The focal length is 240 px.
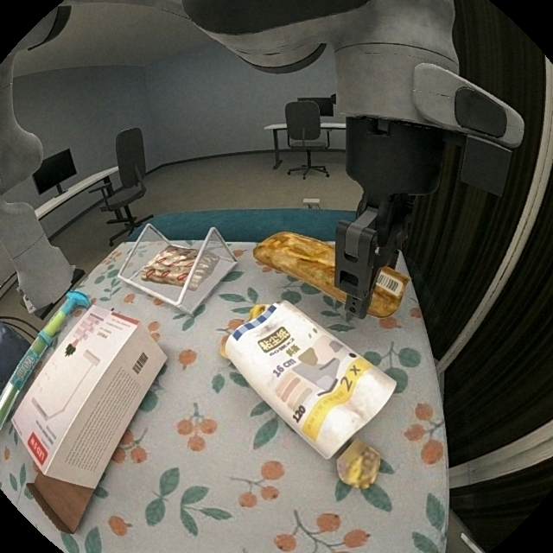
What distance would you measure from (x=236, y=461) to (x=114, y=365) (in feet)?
0.509

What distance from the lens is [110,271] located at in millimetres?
466

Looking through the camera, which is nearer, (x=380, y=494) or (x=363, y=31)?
(x=363, y=31)

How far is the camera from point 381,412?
212 mm

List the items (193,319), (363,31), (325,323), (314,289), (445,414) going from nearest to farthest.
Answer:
(363,31) < (325,323) < (193,319) < (314,289) < (445,414)

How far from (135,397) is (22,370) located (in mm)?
275

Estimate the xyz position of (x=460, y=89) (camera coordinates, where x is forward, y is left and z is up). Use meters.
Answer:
(0.070, -0.095, 0.097)

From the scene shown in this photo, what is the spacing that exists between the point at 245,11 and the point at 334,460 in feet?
1.113

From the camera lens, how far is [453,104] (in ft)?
0.259

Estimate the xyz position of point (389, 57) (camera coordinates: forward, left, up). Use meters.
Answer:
(0.079, -0.060, 0.116)

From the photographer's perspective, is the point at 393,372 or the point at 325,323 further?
the point at 325,323

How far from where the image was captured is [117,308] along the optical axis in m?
0.368

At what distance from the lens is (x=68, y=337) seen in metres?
0.210

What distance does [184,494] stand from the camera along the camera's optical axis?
0.504 feet

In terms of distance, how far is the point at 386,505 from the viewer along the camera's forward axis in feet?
0.435

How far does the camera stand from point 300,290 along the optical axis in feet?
1.220

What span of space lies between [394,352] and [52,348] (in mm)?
567
